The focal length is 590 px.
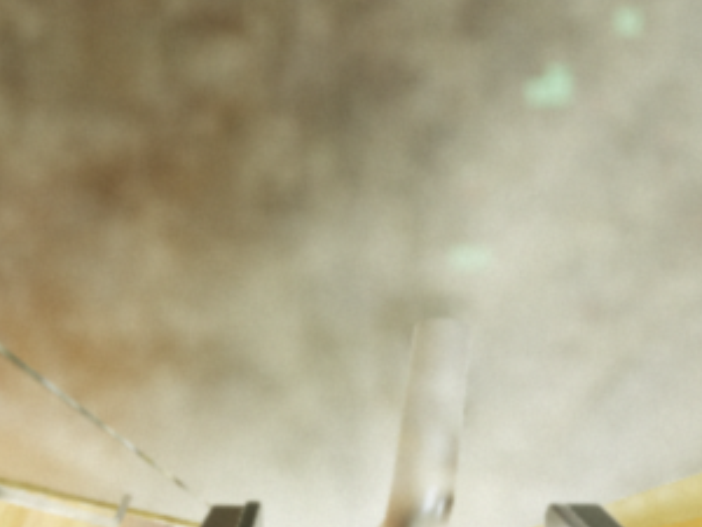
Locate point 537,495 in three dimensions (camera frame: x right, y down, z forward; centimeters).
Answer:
(6.2, 7.7, 19.2)

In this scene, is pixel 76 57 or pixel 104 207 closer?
pixel 76 57

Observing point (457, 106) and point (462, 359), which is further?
point (462, 359)

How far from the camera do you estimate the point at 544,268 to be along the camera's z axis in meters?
0.076

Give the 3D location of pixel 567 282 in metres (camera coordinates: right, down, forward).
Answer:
(0.029, 0.003, 0.078)

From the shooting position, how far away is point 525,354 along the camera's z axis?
0.328ft

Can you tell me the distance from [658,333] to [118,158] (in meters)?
0.078

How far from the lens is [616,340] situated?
89 millimetres

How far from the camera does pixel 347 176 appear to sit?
0.068m

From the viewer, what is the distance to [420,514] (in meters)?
0.070

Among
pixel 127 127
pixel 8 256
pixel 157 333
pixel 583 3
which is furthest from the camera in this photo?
pixel 157 333

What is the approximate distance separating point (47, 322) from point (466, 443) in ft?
0.356

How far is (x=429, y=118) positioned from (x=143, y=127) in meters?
0.033

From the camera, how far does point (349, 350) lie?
11.4 cm

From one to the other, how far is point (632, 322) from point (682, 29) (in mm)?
49

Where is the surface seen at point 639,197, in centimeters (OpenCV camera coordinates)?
(3.0, -0.7, 6.2)

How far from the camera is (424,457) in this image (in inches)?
2.85

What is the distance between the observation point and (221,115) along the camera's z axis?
64 millimetres

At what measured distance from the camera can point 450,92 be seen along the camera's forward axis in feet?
0.180

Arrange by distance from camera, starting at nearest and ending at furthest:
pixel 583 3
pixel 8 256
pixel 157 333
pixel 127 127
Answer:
pixel 583 3
pixel 127 127
pixel 8 256
pixel 157 333

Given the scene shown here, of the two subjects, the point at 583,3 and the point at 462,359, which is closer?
the point at 583,3
